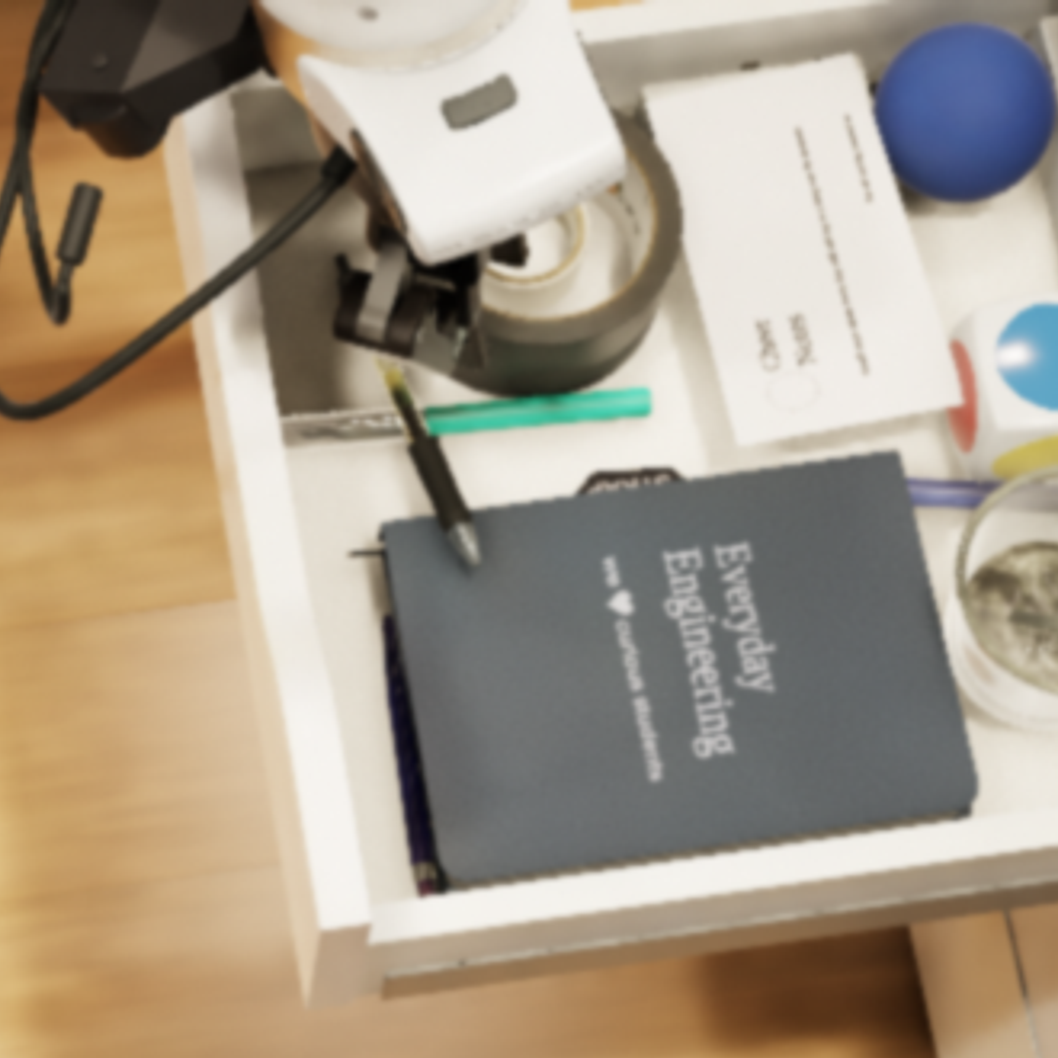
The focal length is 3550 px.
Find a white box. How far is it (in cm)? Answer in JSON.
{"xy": [819, 344], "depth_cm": 121.5}
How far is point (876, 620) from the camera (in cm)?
119.1
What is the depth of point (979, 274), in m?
1.26
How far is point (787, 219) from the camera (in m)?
1.23
